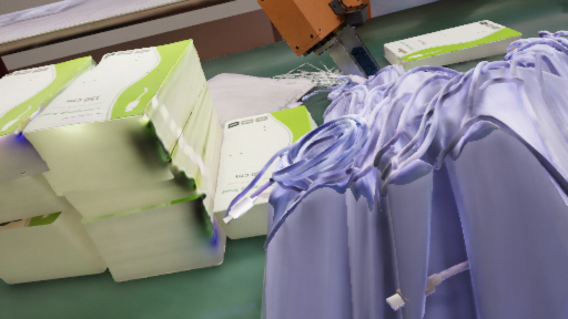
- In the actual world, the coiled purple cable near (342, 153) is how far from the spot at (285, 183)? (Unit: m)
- 0.059m
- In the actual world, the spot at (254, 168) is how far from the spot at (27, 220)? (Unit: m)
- 0.202m
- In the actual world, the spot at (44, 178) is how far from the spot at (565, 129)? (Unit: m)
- 0.370m
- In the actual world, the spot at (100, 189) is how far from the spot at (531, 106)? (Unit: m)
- 0.315m
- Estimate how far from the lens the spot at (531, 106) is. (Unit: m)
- 0.276m
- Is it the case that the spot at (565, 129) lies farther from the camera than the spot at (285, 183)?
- no
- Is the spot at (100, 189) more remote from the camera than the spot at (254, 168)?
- no
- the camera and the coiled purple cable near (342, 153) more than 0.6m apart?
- no
